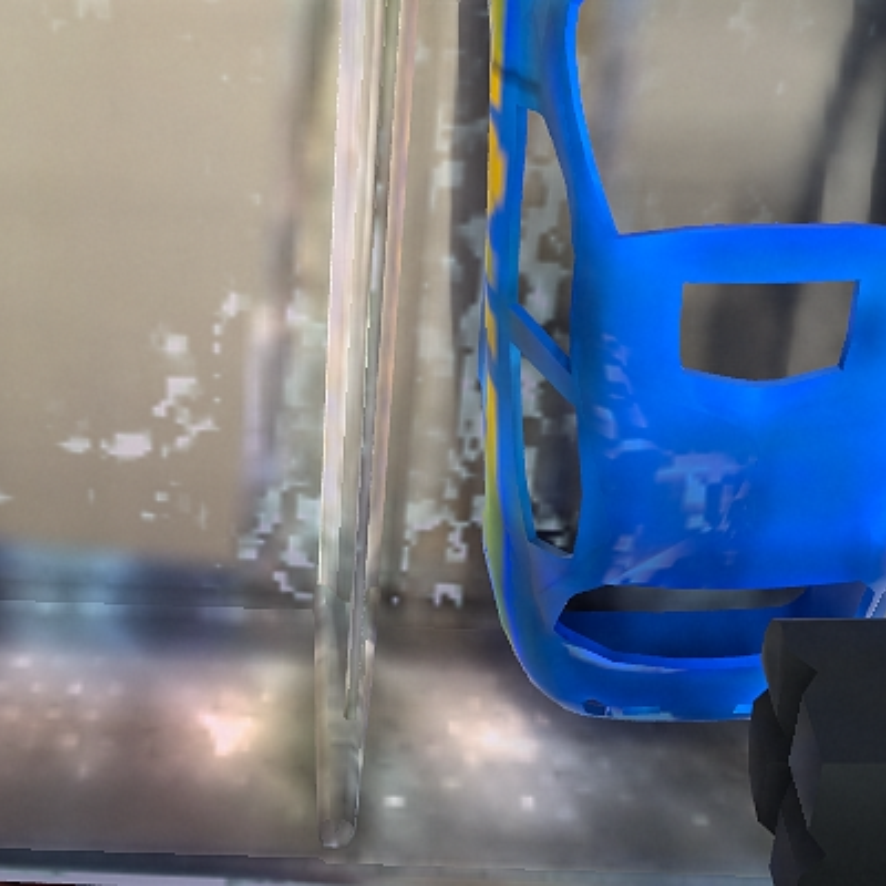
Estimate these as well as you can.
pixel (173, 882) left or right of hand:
left
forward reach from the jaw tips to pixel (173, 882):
3.5 cm
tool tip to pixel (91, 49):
8.4 cm
